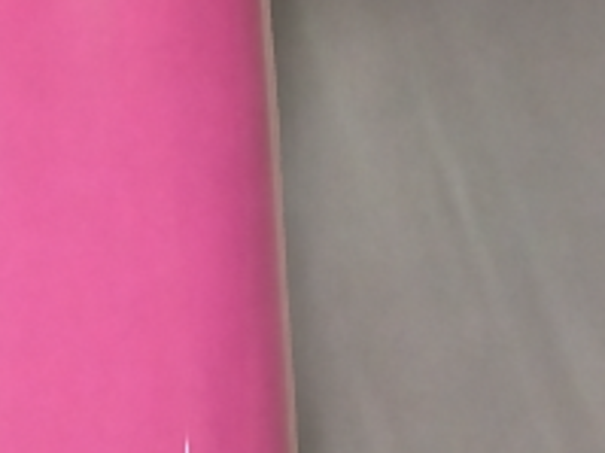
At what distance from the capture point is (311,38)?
0.552ft

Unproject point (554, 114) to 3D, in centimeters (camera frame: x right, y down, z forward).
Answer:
(1.8, -0.8, 16.6)

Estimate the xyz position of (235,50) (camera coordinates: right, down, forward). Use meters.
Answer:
(-0.004, -0.010, 0.126)

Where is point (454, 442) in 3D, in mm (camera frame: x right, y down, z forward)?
(11, 15, 159)

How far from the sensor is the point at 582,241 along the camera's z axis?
16.3cm

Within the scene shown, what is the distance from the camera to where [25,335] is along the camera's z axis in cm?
12.2

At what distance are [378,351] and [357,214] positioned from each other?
0.034 ft

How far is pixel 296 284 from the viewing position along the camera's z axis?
0.163 meters

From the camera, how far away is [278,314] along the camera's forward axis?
12.9 cm

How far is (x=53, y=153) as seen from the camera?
4.80 inches

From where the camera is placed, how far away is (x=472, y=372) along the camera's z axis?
160 millimetres

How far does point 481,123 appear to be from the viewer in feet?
0.544

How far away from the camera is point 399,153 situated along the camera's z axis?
165mm
